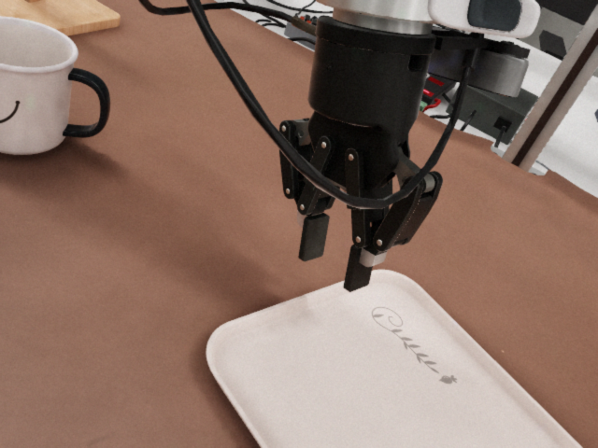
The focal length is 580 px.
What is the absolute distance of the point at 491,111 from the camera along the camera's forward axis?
0.879 m

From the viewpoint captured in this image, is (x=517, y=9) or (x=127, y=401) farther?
(x=127, y=401)

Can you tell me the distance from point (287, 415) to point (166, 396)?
81 mm

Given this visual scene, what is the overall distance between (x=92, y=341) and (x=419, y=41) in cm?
28.5

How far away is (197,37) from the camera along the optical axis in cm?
82.8

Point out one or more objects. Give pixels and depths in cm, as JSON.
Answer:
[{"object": "white cup", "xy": [35, 107], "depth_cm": 48.1}]

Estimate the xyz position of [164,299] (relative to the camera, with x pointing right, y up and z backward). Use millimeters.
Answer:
(-101, -57, -435)

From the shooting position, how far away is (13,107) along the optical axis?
1.552 ft

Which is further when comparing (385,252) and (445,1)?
(385,252)

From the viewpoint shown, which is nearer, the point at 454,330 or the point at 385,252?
the point at 385,252

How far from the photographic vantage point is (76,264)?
43.5 centimetres

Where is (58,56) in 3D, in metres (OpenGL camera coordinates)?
(-0.219, 0.153, -0.526)

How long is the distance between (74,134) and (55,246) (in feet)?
0.438

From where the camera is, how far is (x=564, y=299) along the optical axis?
603mm

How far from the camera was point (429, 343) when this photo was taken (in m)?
0.482

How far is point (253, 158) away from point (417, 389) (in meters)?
0.306

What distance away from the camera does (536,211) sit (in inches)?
29.06

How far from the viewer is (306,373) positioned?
41.8 cm
